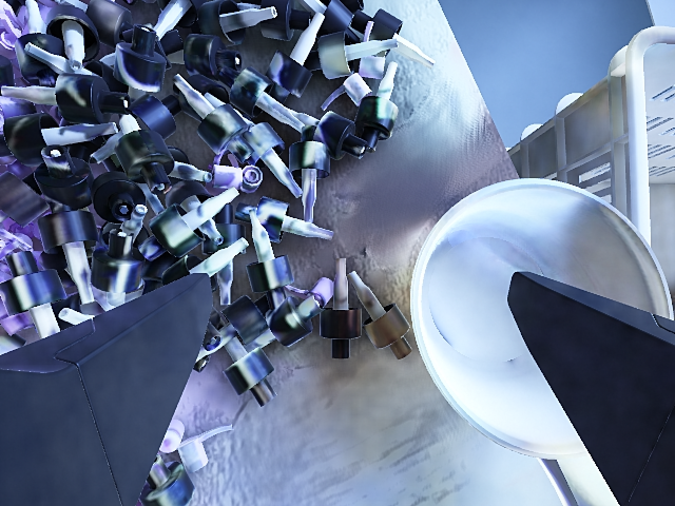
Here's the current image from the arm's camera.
**What distance is there between the purple cap near <326, 292> and the stray cap near <192, 463>?**
roughly 5.9 inches

**Quick check: how far is the spot at pixel <415, 135> from the spot at pixel <226, 319>?**
roughly 8.2 inches

**Along the viewing direction, how far away is the stray cap near <192, 463>?**
roughly 10.5 inches

**what is distance of the purple cap near <326, 292> to the camera**
roughly 11.1 inches

**From the camera, how far is the spot at pixel <477, 25>?**
roughly 30.6 inches

**From where the camera is, is the spot at pixel <167, 317> the more distant one compared to the spot at pixel <400, 469>? (Y/N)**
N

